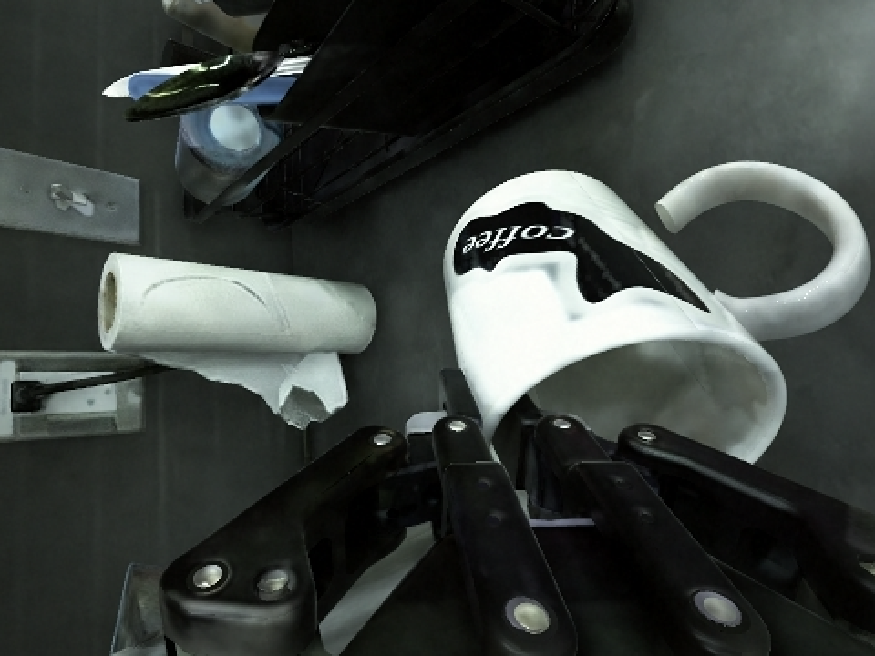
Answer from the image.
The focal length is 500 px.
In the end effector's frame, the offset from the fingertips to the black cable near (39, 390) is 25.7 cm left, 6.9 cm down and 16.8 cm forward.
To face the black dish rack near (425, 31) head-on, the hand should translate 0.7 cm left and 13.4 cm up.
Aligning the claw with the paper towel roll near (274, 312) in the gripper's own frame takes 10.9 cm left and 3.1 cm down.
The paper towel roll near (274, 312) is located 24.7 cm from the end effector's fingertips.
